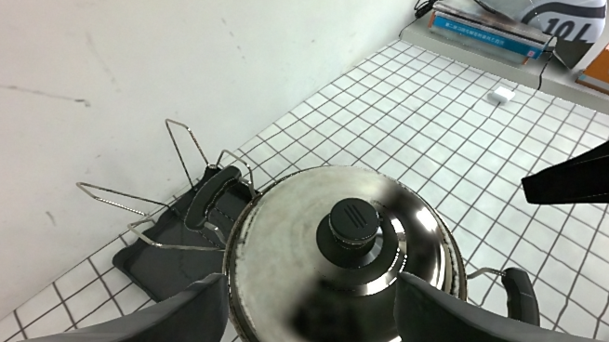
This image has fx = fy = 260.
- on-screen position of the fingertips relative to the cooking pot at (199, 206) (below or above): Below
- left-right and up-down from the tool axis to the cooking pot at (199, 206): 10 centimeters to the left / 1 centimeter up
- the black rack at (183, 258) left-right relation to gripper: Left
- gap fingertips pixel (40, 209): 36 centimeters
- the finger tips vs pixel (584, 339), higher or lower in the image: Higher
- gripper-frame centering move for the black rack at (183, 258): 18 centimeters to the left / 9 centimeters down
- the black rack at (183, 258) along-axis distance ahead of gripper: 25 centimeters
